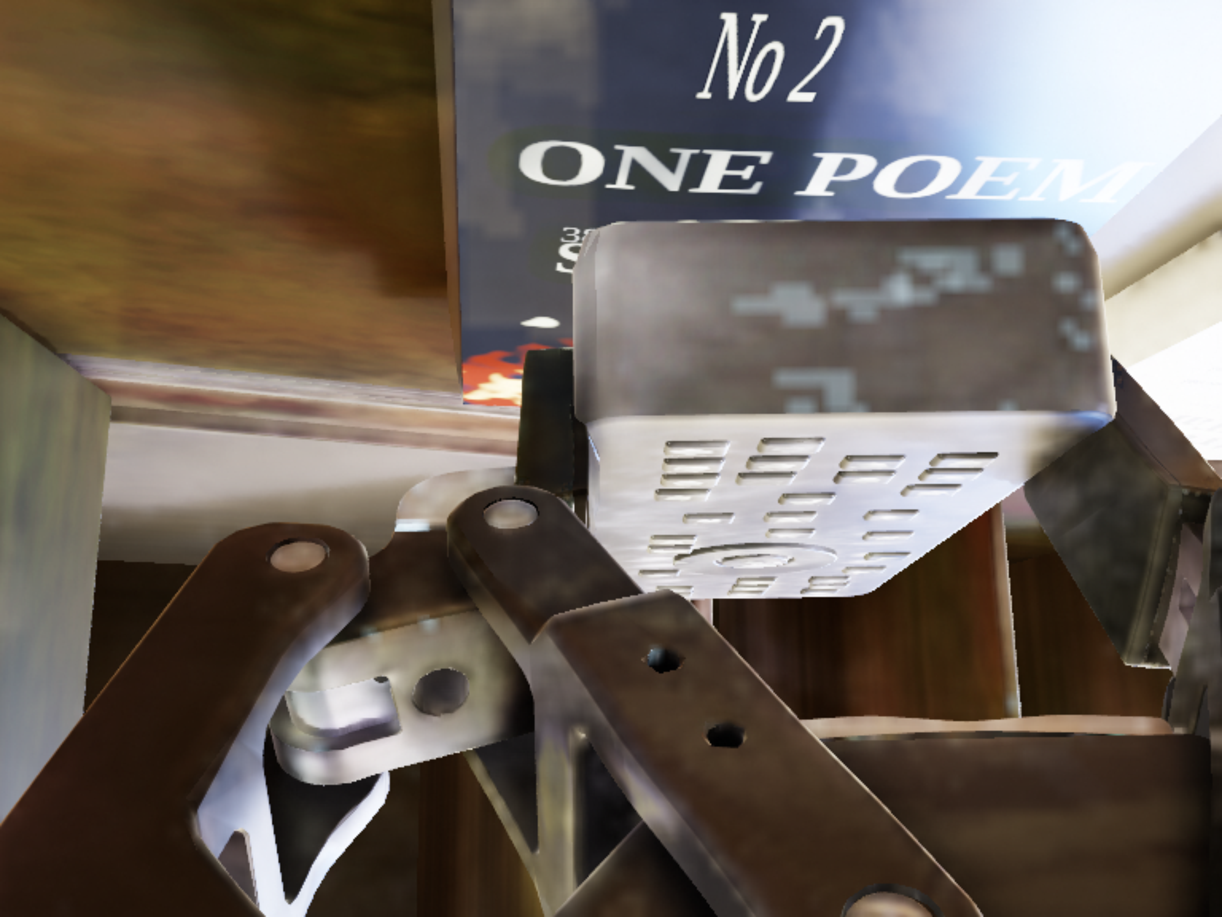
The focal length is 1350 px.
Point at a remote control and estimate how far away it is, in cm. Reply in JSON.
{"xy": [766, 386], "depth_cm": 14.0}
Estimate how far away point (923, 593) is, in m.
0.533
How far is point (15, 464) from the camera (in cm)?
33.5
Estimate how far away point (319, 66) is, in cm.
23.3
